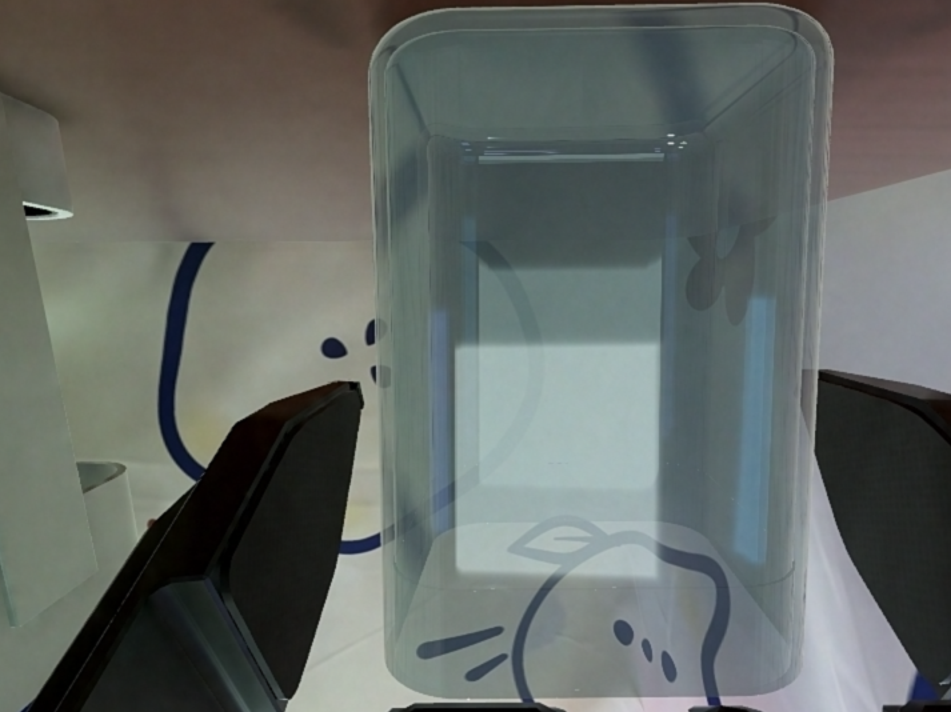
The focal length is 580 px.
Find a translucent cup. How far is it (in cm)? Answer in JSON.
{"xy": [519, 556], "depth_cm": 8.7}
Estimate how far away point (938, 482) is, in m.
0.07
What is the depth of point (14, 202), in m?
0.11
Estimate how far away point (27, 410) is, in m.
0.11
